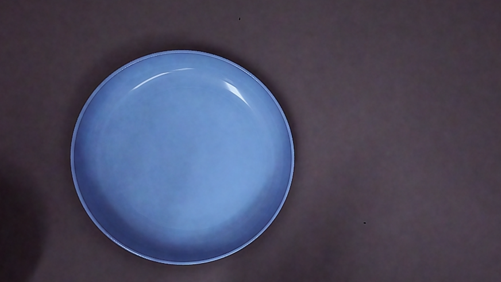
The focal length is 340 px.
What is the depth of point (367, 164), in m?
0.38
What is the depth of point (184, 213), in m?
0.33
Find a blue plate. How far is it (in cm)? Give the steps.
Location: (180, 156)
Edges: (70, 157), (294, 157)
Size in pixels = 294 − 70 = 224 px
Real size ≈ 20.1 cm
Depth = focal length × real size ÷ size in pixels = 340 × 20.1 ÷ 224 = 30.5 cm
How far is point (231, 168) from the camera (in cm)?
33.9
